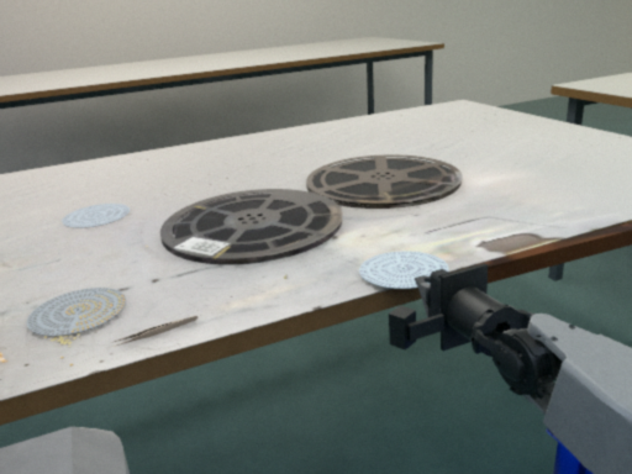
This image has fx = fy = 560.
> Estimate the distance that separates pixel column 120, row 219 and pixel column 570, row 458.
[A] 34.7 inches
[B] 24.1 inches
[C] 49.9 inches
A
> Which sits closer to the camera, the black chip reel at column 245, row 235 or the tweezers at column 167, row 326, in this frame?
[A] the black chip reel
[B] the tweezers
B
> Is the round led board at column 46, row 319 set back farther from the camera than pixel column 610, row 154?
[A] No
[B] Yes
A
